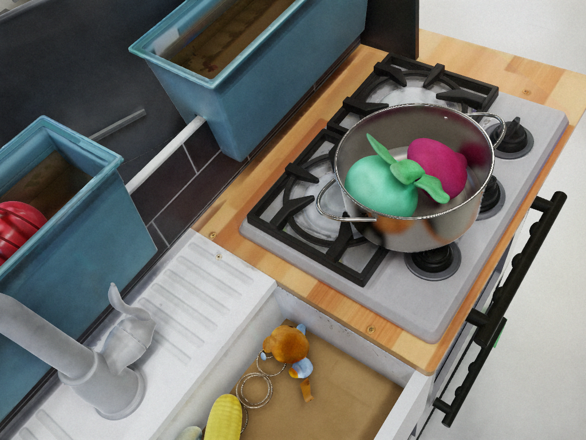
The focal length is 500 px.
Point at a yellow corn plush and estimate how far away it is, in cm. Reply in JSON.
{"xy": [228, 417], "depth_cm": 48.4}
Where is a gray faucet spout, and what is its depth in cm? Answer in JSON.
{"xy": [59, 353], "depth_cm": 34.5}
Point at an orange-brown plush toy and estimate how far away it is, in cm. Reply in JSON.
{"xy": [289, 349], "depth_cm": 50.9}
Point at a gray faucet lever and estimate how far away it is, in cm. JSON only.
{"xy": [131, 328], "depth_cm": 40.8}
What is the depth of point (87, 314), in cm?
41.8
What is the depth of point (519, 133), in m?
0.499
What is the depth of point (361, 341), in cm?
45.8
